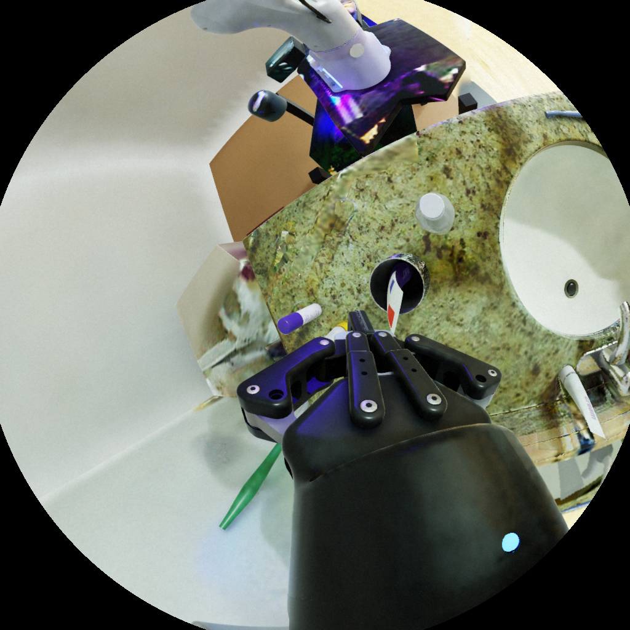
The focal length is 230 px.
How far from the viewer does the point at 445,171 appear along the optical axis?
0.931ft

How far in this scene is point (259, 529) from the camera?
0.996ft

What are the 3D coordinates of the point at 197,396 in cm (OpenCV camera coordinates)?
(-75.1, 52.2, 127.6)

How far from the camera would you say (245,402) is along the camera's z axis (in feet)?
0.270

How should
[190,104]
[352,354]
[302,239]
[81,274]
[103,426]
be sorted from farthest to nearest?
[190,104] > [81,274] > [103,426] > [302,239] > [352,354]

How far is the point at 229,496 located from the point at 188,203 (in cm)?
190.7

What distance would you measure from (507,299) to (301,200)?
44.0cm

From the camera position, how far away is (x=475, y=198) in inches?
10.71

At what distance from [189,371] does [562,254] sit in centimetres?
175.6

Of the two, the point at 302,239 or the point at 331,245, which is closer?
the point at 331,245

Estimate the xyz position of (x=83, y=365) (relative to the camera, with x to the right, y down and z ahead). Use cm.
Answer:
(-123.9, 26.9, 76.2)

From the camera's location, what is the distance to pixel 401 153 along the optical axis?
311 mm

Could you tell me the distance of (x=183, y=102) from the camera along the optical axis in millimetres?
878

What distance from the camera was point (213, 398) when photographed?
1.293 meters

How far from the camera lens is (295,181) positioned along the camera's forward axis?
133.0 cm

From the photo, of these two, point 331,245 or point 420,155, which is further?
point 331,245

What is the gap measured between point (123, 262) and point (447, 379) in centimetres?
162.1
